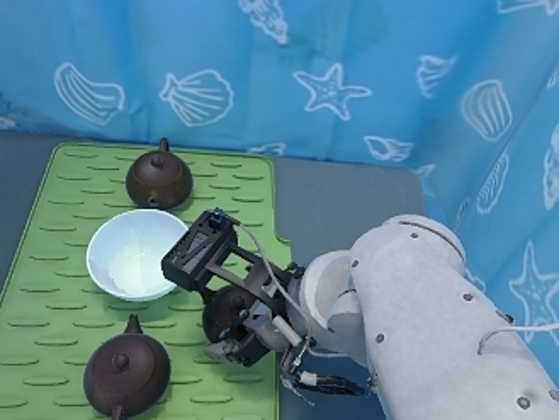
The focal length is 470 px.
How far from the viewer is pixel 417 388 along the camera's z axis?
0.220 metres

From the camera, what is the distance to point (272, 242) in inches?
24.36

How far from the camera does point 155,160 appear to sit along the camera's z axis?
0.582 m

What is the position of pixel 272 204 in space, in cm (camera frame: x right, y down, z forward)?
(-0.9, -0.7, 65.4)

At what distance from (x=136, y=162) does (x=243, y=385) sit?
11.74 inches

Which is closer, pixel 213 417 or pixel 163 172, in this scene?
pixel 213 417

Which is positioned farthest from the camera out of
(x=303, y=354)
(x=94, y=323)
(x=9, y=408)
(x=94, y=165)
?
(x=94, y=165)

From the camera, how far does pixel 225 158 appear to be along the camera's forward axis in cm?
69.4

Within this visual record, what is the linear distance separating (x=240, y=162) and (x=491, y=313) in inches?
19.75

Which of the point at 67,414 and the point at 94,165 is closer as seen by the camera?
the point at 67,414

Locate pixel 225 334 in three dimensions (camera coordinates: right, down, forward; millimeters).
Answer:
(-52, 120, 463)

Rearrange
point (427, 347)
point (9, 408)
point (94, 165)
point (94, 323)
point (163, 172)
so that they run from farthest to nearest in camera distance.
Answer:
point (94, 165), point (163, 172), point (94, 323), point (9, 408), point (427, 347)

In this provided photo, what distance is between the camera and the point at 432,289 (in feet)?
0.846

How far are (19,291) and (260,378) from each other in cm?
28.7

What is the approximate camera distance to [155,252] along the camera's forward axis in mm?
579

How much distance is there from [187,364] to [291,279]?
19.6 cm

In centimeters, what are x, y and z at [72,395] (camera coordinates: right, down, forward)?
(-20.7, 18.6, 49.1)

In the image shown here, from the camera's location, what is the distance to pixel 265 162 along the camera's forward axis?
69.8 cm

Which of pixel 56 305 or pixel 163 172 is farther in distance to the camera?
pixel 163 172

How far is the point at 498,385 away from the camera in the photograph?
204mm

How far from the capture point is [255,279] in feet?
1.297

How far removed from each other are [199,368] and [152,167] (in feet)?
0.808
